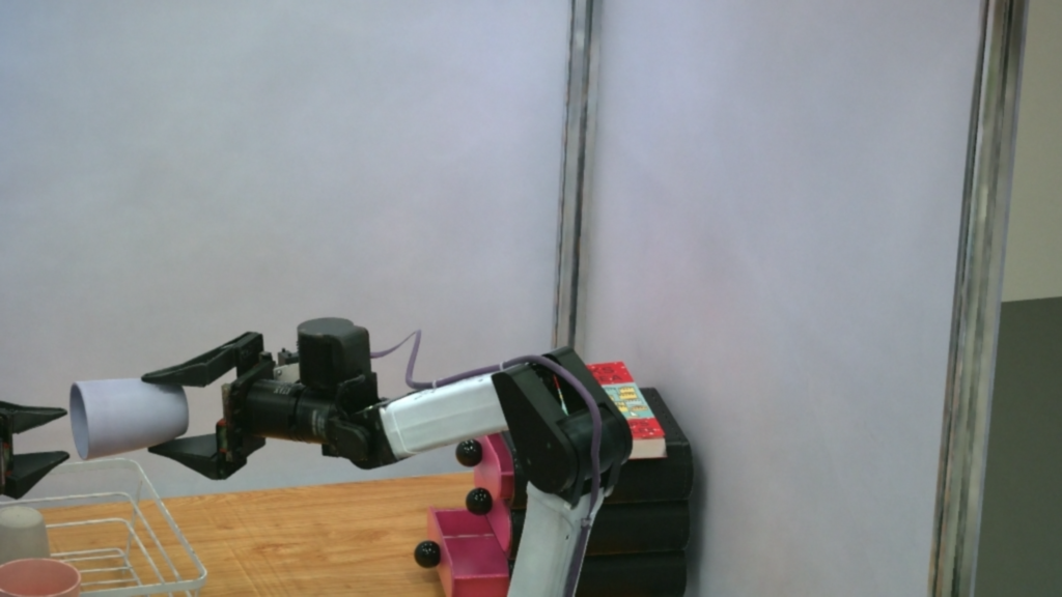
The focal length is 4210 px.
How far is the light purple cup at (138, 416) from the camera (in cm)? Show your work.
Actual span ≈ 12.4 cm
Opposite edges: (70, 421), (188, 413)
Apparent span = sqrt((188 - 70)^2 + (421 - 413)^2) = 118 px
Depth = focal length * actual span / apparent span = 4210 * 12.4 / 118 = 442.4 cm
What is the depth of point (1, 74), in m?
4.494
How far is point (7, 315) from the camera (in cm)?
460.0
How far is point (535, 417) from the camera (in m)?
3.899
